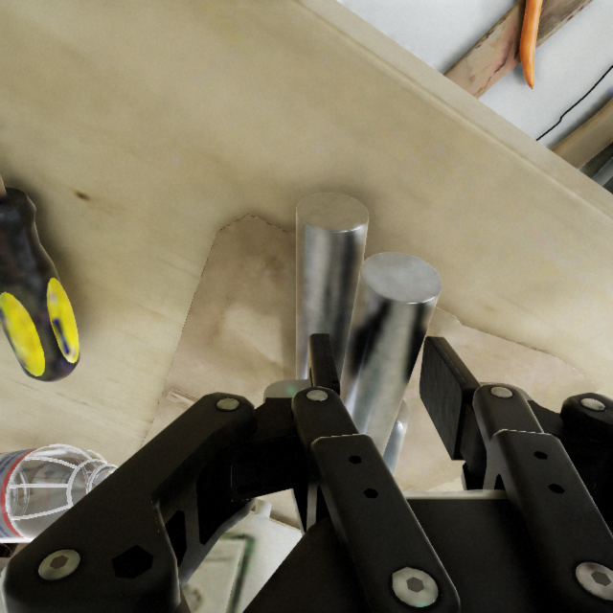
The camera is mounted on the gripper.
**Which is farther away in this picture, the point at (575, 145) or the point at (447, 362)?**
point at (575, 145)

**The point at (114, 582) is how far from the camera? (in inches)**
2.7

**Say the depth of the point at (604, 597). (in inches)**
2.5

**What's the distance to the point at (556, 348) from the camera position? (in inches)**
7.9

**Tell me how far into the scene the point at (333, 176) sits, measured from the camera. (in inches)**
6.4

